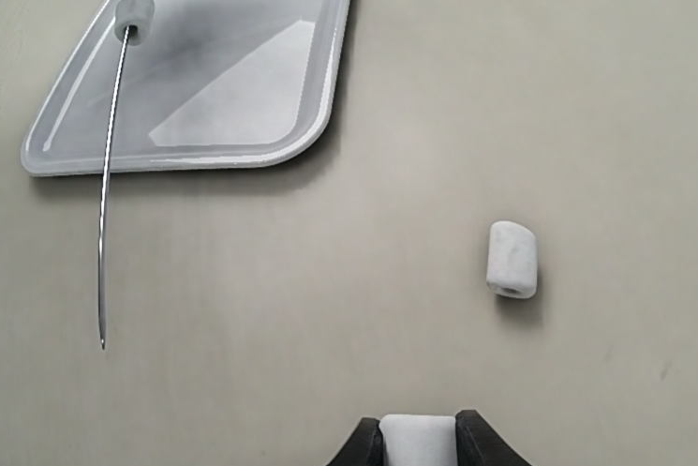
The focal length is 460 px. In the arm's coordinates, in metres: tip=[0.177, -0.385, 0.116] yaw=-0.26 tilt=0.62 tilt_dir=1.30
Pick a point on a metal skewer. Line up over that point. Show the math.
Metal skewer: at (124, 50)
Going straight down, the gripper lands at: (416, 444)
Error right in the picture: about -0.122 m
Error up in the picture: about 0.153 m
Picture right, in the arm's axes = (cos(yaw), sin(yaw)) = (cos(-0.26), sin(-0.26)) = (0.966, -0.257)
Picture up, in the arm's axes = (-sin(yaw), cos(yaw)) = (0.257, 0.966)
Move = error right * picture right + error up * picture up = -0.122 * (0.966, -0.257) + 0.153 * (0.257, 0.966) = (-0.079, 0.179) m
New position = tip + move = (0.177, -0.385) + (-0.079, 0.179) = (0.098, -0.206) m
Distance to move = sqrt((-0.079)^2 + 0.179^2) = 0.196 m
Lined up before the move (within 0.02 m)? 0.196 >= 0.02, so no
